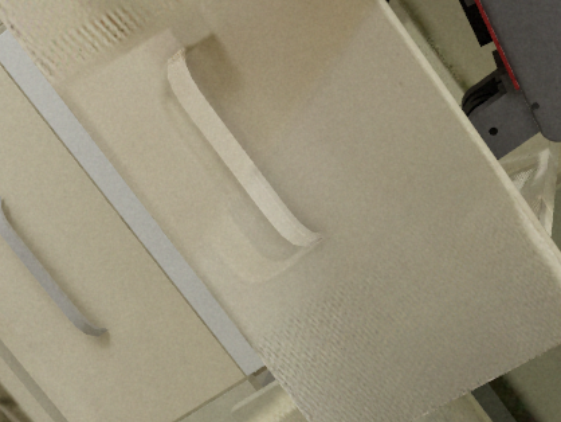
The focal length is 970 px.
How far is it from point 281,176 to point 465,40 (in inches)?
16.97

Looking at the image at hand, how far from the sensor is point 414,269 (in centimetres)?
59.4

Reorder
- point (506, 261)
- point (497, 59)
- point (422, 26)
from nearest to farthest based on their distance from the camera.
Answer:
1. point (506, 261)
2. point (497, 59)
3. point (422, 26)

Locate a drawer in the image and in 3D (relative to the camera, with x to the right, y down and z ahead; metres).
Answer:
(48, 305), at (-0.241, 0.098, 1.044)

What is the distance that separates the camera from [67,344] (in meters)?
1.055

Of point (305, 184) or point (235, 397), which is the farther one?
point (235, 397)

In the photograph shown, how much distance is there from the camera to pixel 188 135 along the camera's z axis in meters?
0.607

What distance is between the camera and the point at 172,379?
1.037m

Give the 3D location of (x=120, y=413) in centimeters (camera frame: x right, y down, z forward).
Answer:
(-17.0, 21.5, 106.8)

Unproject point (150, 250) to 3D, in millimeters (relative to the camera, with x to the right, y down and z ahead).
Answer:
(-129, 39, 991)

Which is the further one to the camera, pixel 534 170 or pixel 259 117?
pixel 534 170

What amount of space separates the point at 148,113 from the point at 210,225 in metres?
0.080

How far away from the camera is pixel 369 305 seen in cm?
61.2

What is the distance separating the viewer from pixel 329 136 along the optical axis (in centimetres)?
57.9

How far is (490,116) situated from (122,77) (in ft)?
0.770

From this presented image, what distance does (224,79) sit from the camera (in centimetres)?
58.6

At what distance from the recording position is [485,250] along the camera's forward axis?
0.576 meters

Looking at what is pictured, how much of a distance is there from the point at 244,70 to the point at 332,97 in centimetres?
5.5
